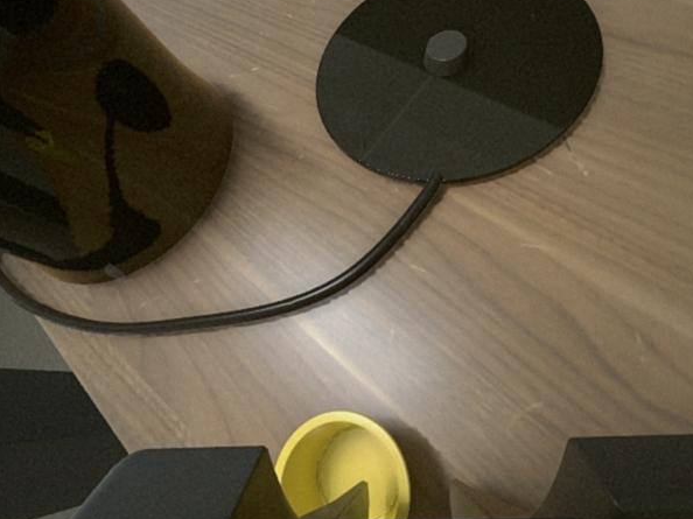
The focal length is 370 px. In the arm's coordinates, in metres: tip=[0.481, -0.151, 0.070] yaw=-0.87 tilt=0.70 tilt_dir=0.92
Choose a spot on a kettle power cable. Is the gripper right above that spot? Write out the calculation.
Kettle power cable: at (98, 327)
Where the gripper would land: (416, 478)
Offset right in the picture ~ -0.183 m
Offset up in the picture ~ 0.078 m
Picture right, in the arm's axes = (cos(yaw), sin(yaw)) = (cos(-0.87), sin(-0.87)) = (0.645, -0.764)
Picture up, in the arm's axes = (-sin(yaw), cos(yaw)) = (0.764, 0.645)
Move = offset right * picture right + offset up * picture up = -0.183 * (0.645, -0.764) + 0.078 * (0.764, 0.645) = (-0.058, 0.190) m
New position = tip + move = (0.481, -0.151) + (-0.058, 0.190) = (0.423, 0.039) m
Length of the move = sqrt((-0.058)**2 + 0.190**2) = 0.199 m
Lined up (within 0.02 m)? 0.199 >= 0.02, so no
